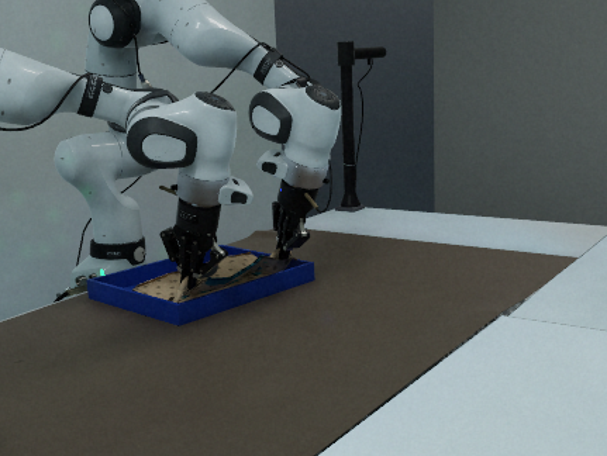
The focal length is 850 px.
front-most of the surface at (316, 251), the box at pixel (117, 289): The box at pixel (117, 289).
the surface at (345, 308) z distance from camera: 1.55 metres.
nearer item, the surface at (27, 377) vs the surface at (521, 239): The surface at (27, 377).
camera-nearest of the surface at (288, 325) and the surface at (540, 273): The surface at (288, 325).
